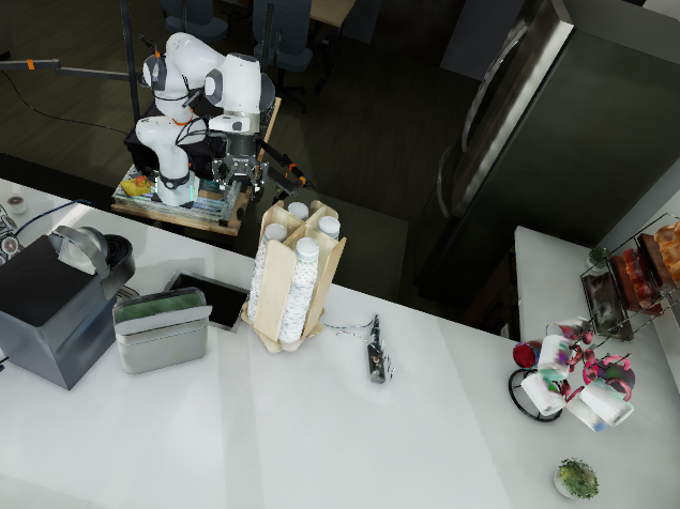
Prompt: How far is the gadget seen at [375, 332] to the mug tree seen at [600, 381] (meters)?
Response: 0.71 m

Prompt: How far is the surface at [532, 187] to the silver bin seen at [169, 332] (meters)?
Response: 1.85 m

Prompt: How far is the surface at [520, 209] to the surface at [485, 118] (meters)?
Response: 0.53 m

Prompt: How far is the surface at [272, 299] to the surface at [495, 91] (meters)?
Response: 1.83 m

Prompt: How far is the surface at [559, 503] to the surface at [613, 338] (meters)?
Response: 0.83 m

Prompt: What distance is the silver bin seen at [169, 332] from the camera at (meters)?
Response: 1.21 m

